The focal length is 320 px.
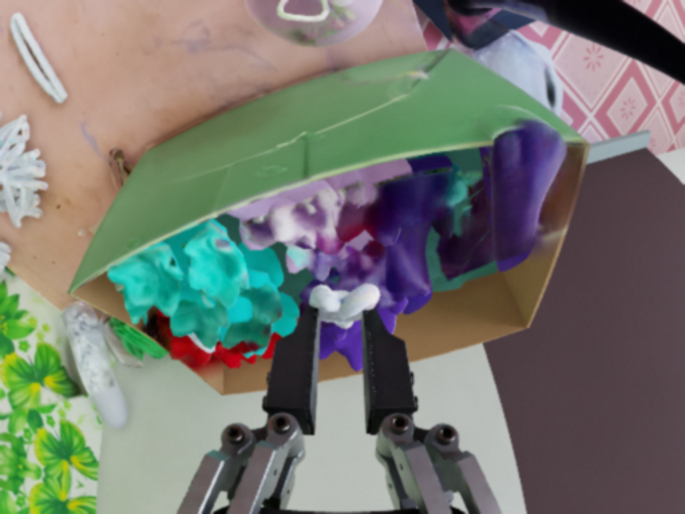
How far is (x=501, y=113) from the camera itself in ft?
0.283

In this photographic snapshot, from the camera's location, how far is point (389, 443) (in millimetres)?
76

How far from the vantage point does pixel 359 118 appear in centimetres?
12.3

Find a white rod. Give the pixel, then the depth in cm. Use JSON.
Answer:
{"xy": [8, 137], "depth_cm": 15.2}

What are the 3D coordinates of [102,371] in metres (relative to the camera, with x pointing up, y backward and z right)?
(-0.167, -0.353, -0.351)

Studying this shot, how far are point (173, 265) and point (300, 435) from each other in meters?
0.083

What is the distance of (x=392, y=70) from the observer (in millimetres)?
166

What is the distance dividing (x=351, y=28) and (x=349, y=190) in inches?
2.59

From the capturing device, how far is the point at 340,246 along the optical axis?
0.429 ft

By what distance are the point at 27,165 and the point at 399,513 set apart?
36.0 centimetres

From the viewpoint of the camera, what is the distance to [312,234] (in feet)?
0.437

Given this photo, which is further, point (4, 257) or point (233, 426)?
point (4, 257)

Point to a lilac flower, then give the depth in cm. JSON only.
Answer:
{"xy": [286, 214], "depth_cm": 13.0}

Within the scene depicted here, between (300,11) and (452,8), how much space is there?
0.536m

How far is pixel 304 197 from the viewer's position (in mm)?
126

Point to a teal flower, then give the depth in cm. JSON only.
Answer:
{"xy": [139, 276], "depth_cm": 12.2}

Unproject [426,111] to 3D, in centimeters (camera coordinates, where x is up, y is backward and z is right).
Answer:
(5.8, -11.5, 3.3)

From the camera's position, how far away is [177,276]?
0.392 ft

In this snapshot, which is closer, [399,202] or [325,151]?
[325,151]
